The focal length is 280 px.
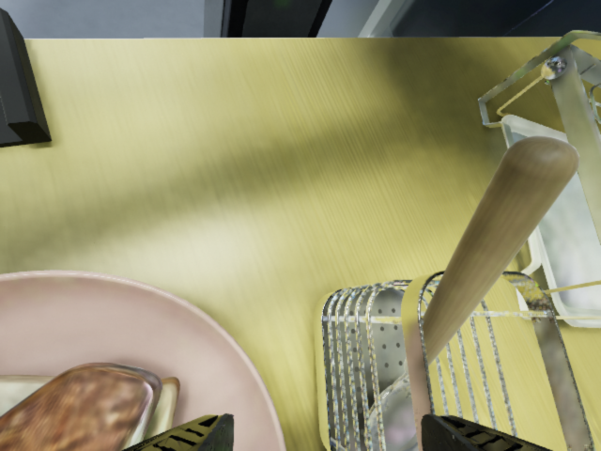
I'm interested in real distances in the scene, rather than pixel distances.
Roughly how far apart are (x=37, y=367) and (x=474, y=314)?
22.4cm

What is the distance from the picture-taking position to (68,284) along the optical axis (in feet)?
0.431

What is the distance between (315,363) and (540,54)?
14.07 inches

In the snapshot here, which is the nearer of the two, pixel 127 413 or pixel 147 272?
pixel 127 413

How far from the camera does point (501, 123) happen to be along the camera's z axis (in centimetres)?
30.2

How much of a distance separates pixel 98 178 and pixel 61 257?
0.050m

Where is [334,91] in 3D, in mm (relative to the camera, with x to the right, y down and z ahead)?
(32, -124, 258)

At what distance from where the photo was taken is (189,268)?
0.566 feet

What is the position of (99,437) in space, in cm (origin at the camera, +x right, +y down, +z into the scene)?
(-7.8, 8.2, 10.8)

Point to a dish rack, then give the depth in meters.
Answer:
(559, 73), 0.258 meters

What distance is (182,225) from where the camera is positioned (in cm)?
17.8

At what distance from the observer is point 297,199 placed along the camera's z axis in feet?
0.697

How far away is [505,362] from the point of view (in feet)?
0.778

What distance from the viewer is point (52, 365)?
0.136m

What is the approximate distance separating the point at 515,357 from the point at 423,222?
141 mm

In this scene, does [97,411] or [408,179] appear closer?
[97,411]

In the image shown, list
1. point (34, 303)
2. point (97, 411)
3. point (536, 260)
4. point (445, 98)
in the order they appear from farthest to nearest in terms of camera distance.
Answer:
point (445, 98)
point (536, 260)
point (34, 303)
point (97, 411)

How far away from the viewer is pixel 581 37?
25.2 cm

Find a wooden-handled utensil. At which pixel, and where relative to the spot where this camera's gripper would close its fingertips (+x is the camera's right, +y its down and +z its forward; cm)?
(506, 208), offset (4.6, -5.1, 0.5)
